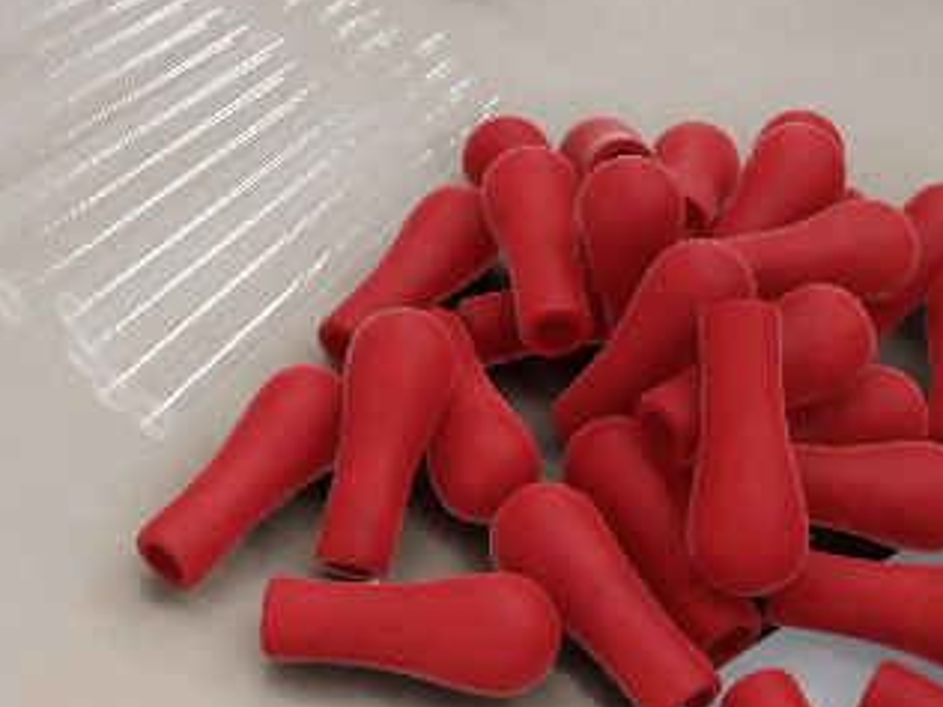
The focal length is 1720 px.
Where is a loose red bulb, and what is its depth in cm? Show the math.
Pixel: (314, 624)
Edge pixels: (259, 635), (561, 635)
Span in the image = 561 - 259 = 302 px
Real span ~ 3.8 cm
Distance from the camera = focal length * real span / span in the image = 1720 * 3.8 / 302 = 21.6 cm
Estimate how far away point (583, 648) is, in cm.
22.8
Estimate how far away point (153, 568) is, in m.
0.231
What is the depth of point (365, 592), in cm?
21.8
